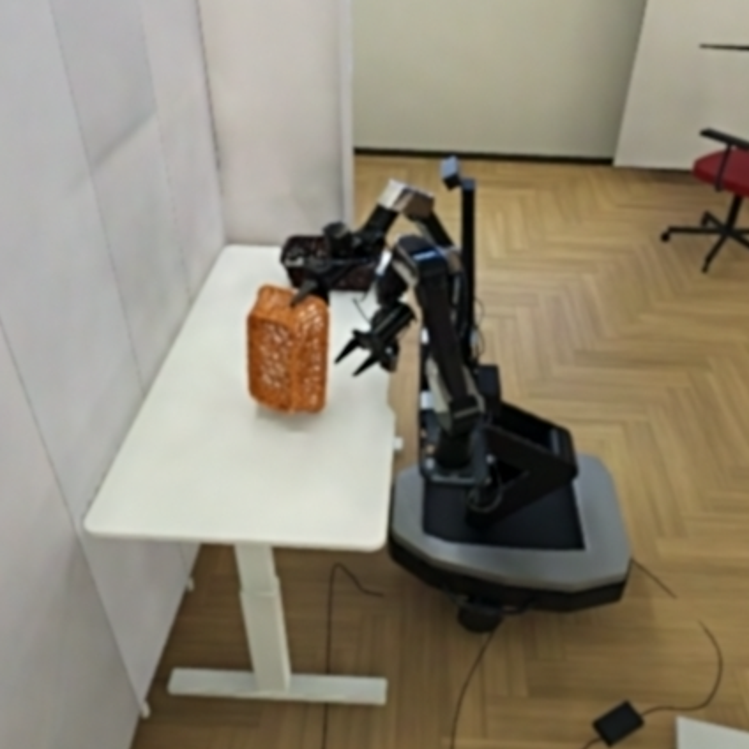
1. Determine the physical width of the orange brown basket at pixel x=264, y=311. (in m)
0.19 m
2. What is the real-world size of the orange brown basket at pixel x=264, y=311 at its longest in m?
0.29 m
3. How far is the orange brown basket at pixel x=264, y=311 from me, looking through this camera in m?
1.60 m
